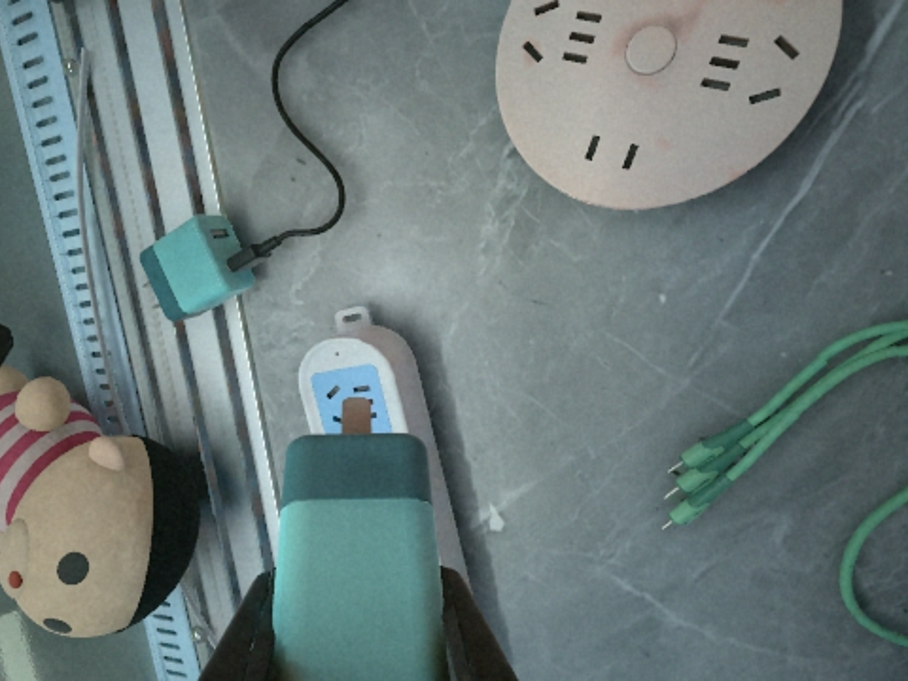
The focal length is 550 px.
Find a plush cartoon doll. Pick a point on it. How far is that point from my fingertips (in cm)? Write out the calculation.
Where the fingertips would meet: pixel (360, 601), depth ≈ 9.7 cm
Plush cartoon doll: pixel (116, 519), depth ≈ 26.5 cm
Ahead = object depth − fingertip depth = 26.5 − 9.7 = 16.8 cm
Right of the fingertips ≈ -12.3 cm
Down from the fingertips ≈ 4.0 cm
Distance = √(ahead² + right² + down²) = √(16.8² + (-12.3)² + 4.0²) = 21.2 cm
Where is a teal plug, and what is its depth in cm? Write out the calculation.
Pixel: (333, 587)
Edge pixels: (278, 539), (436, 539)
Span in the image = 436 − 278 = 158 px
Physical span ≈ 2.5 cm
Distance = focal length × physical span / span in the image = 550 × 2.5 / 158 = 8.7 cm
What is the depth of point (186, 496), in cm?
29.7
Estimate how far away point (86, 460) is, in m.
0.278
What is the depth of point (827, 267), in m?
0.196
